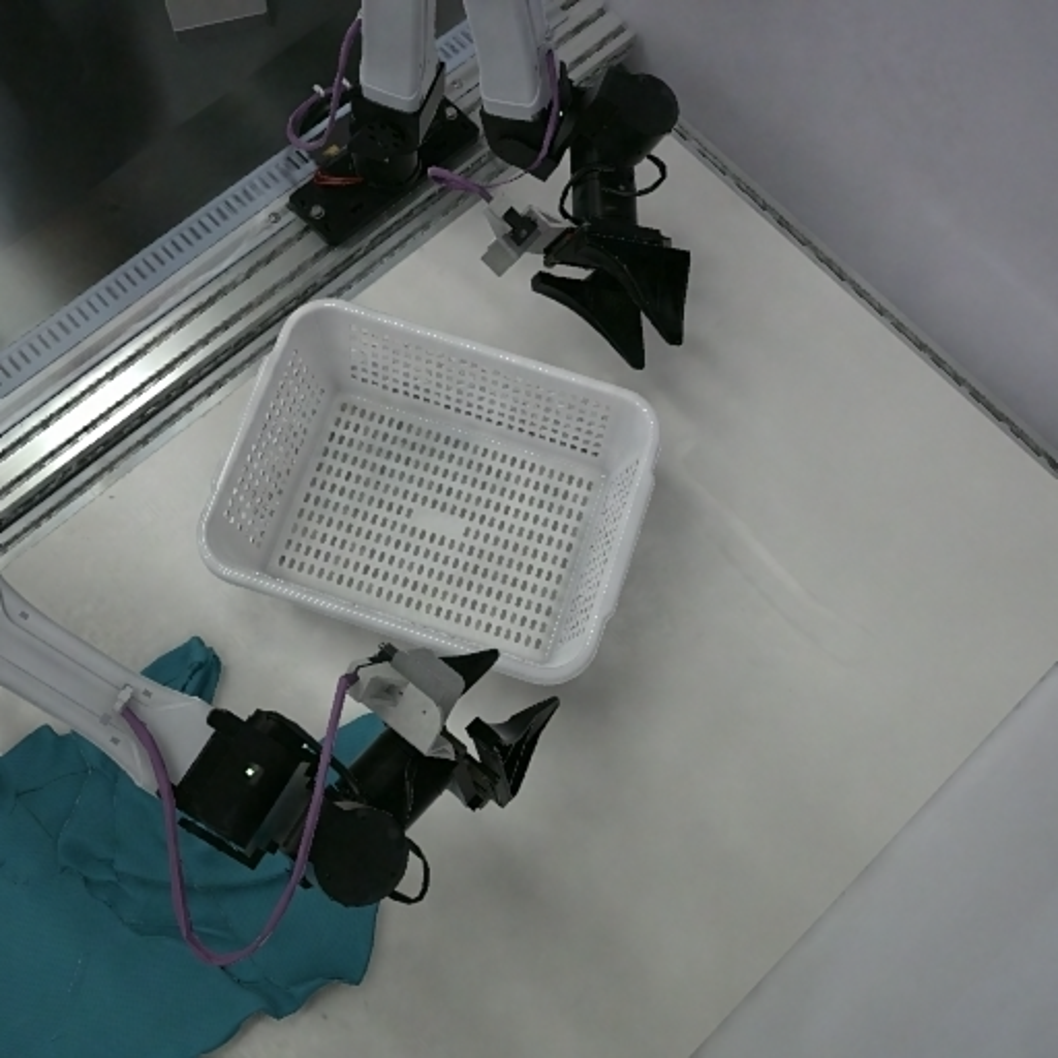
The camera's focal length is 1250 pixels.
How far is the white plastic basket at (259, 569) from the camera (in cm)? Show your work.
Physical size ≈ 34.6 cm
Opposite edges: (235, 423), (631, 553)
Size in the image = √((631 − 235)² + (553 − 423)²) = 417 px
Depth = focal length × physical size ÷ size in the image = 1250 × 34.6 ÷ 417 = 103.7 cm
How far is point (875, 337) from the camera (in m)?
1.220
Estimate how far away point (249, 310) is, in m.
1.206
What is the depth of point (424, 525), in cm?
113.1
